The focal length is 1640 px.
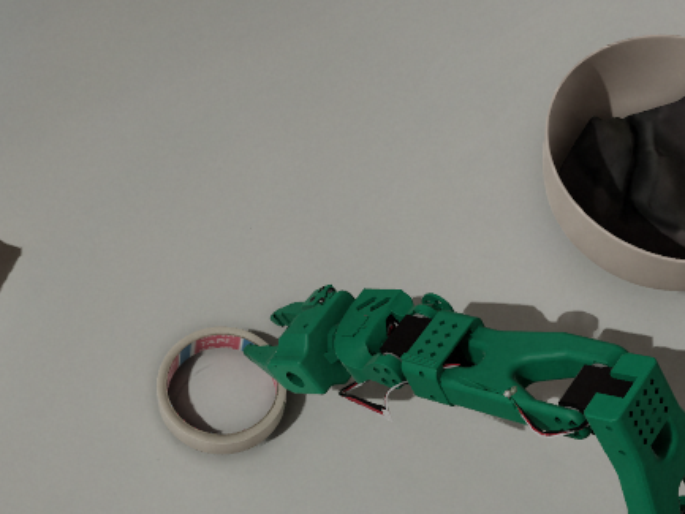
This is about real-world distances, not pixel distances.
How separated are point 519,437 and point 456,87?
0.305 metres

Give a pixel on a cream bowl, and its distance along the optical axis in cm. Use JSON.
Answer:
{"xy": [681, 60], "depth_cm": 126.4}

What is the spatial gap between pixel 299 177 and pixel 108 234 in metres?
0.154

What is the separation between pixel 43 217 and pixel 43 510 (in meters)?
0.234

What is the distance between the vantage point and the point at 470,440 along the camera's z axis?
116.2 cm

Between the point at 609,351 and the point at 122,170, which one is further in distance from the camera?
the point at 122,170

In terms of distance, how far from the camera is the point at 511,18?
1.357 meters

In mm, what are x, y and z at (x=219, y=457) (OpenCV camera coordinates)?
(-86, 140, 1141)

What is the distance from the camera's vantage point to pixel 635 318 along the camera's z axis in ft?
4.009

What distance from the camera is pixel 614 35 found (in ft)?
4.448

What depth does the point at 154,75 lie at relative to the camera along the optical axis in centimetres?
130.2

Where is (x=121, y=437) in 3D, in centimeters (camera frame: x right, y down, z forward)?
(-15.5, 12.6, 114.3)

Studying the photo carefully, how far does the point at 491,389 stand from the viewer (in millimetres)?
972

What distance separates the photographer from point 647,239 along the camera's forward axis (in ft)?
4.085

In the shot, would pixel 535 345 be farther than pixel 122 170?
No

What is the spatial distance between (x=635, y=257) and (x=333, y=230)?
0.230 meters

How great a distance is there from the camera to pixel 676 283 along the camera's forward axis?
1.180 metres
